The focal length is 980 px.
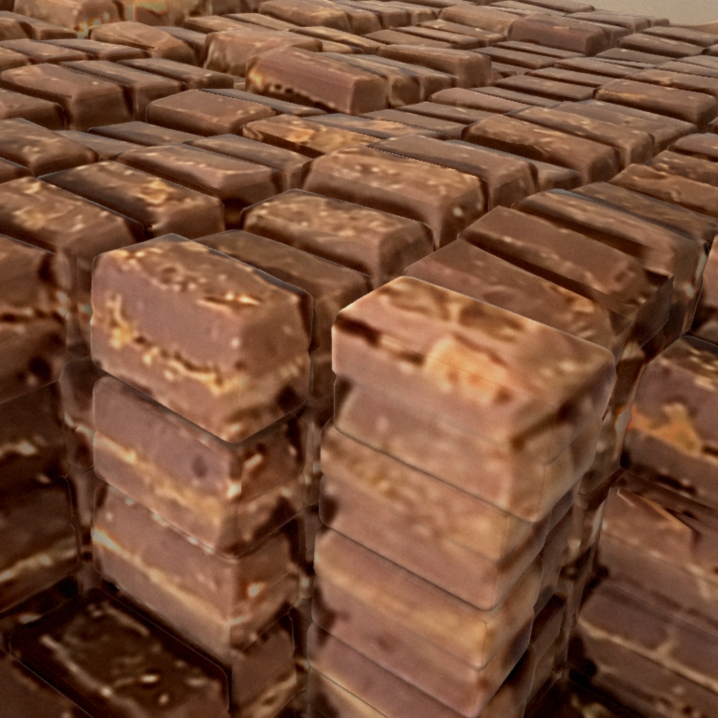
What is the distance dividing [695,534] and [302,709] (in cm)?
12.4

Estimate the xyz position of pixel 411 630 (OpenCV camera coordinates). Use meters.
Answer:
(0.014, 0.070, 0.253)

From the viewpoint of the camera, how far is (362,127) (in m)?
0.365

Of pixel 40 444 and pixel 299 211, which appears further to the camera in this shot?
pixel 299 211

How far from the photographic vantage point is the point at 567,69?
1.703 feet

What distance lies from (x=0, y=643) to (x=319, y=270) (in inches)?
5.16

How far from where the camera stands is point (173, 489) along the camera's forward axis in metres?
0.248

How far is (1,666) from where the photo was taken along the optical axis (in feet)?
0.815

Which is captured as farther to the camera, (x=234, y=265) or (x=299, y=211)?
(x=299, y=211)

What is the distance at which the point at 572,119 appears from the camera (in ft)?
1.264

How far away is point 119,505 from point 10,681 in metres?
0.051

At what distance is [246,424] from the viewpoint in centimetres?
23.1

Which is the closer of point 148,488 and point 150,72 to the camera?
point 148,488

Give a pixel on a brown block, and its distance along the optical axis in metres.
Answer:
[255,344], 0.224 metres

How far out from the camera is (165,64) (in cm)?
43.0

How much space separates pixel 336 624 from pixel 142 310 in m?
0.102

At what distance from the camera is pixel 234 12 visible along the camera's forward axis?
552 mm

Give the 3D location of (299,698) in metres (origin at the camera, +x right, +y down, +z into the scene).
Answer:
(-0.018, 0.100, 0.289)
